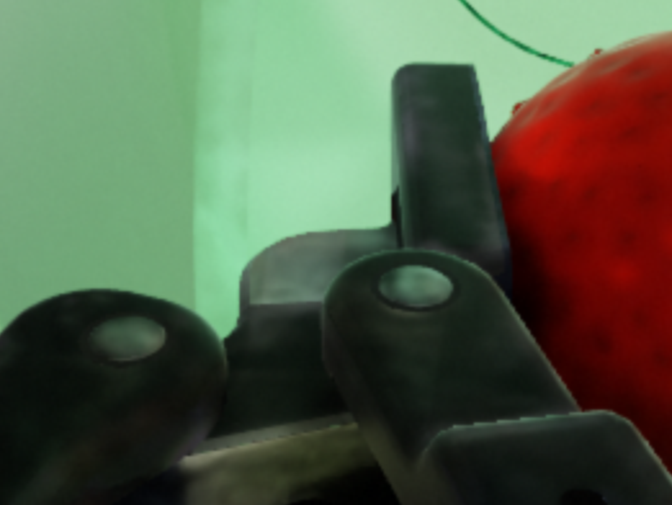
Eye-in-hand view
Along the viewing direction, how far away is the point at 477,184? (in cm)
It's roughly 14.4 cm from the lens.

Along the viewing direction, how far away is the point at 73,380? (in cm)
It's roughly 11.7 cm from the lens.

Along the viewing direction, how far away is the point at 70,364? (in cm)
It's roughly 11.8 cm from the lens.

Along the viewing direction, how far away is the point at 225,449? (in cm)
It's roughly 12.0 cm from the lens.

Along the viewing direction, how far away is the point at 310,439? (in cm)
It's roughly 12.2 cm from the lens.

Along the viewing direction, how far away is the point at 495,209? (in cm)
It's roughly 14.1 cm from the lens.

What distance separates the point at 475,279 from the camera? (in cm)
About 12.7 cm from the camera.

